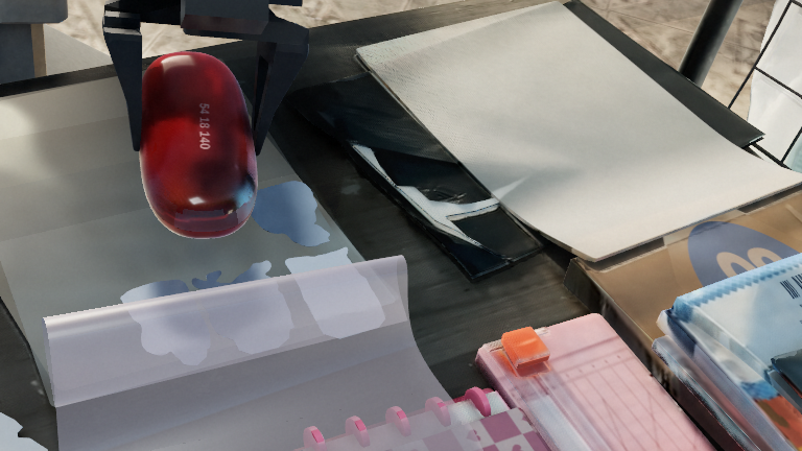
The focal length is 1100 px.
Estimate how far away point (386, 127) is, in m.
0.85
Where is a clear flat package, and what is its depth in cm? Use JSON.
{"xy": [712, 396], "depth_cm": 64.1}
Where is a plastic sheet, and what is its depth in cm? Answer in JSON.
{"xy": [356, 256], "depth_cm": 74.1}
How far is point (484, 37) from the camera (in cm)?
95.6
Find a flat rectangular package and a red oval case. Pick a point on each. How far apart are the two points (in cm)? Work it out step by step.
Flat rectangular package: pixel (788, 432), depth ≈ 61.3 cm
Red oval case: pixel (190, 182), depth ≈ 62.3 cm
Gap in the image plane ≈ 36.4 cm
Depth gap = 62.3 - 61.3 = 1.0 cm
Distance = √(gap in the image plane² + depth gap²) = √(36.4² + 1.0²) = 36.4 cm
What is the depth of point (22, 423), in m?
0.61
